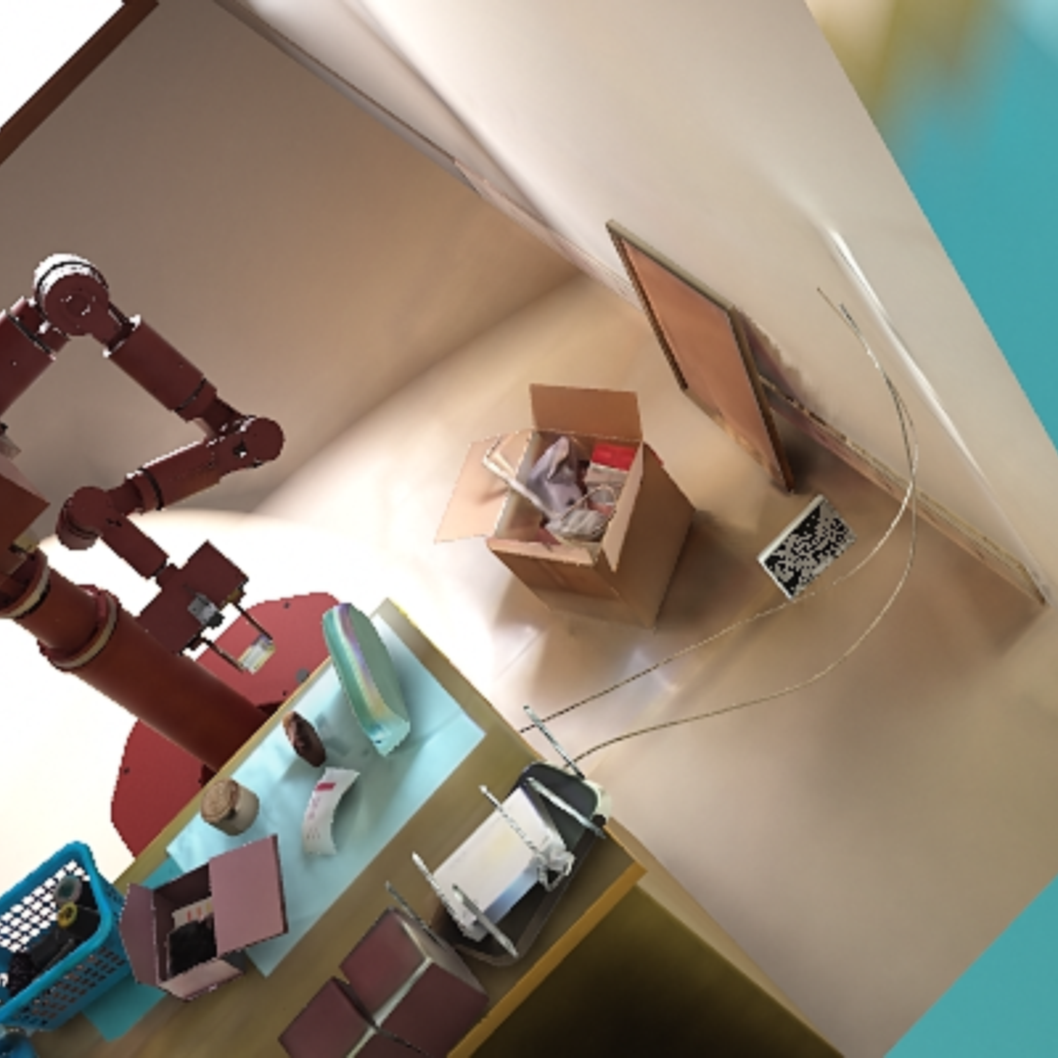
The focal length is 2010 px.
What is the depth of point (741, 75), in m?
2.142
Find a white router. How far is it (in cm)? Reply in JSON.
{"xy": [503, 860], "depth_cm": 236.6}
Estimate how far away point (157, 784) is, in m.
3.534
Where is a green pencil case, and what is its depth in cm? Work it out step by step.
Pixel: (366, 675)
Edge pixels: (340, 603), (394, 747)
Size in the image = √((394 - 340)² + (747 - 603)²) = 154 px
Actual size ≈ 20.4 cm
Distance from the camera = focal length × actual size / size in the image = 2010 × 20.4 / 154 = 266.3 cm
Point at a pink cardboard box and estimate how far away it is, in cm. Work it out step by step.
Pixel: (252, 890)
Edge pixels: (127, 954), (285, 898)
Size in the image = √((285 - 127)² + (954 - 898)²) = 168 px
Actual size ≈ 21.6 cm
Distance from the camera = focal length × actual size / size in the image = 2010 × 21.6 / 168 = 258.4 cm
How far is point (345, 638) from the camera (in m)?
2.606
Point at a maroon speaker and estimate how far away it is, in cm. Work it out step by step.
Pixel: (427, 1011)
Edge pixels: (360, 940), (466, 1028)
Size in the image = √((466 - 360)² + (1028 - 940)²) = 138 px
Actual size ≈ 16.9 cm
Distance from the camera = focal length × actual size / size in the image = 2010 × 16.9 / 138 = 246.2 cm
